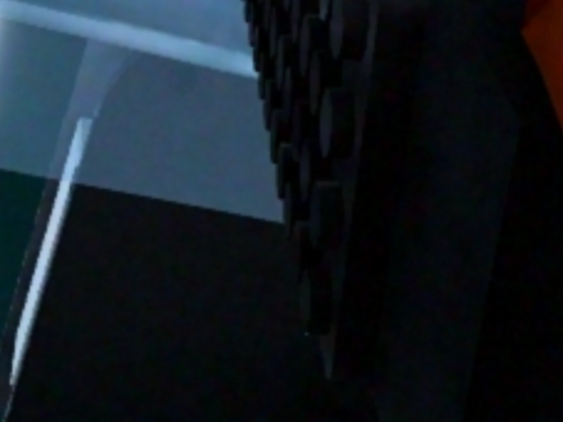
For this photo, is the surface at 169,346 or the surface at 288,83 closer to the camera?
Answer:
surface at 288,83
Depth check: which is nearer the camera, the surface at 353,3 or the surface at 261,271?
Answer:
surface at 353,3
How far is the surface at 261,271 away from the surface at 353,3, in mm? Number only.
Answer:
526
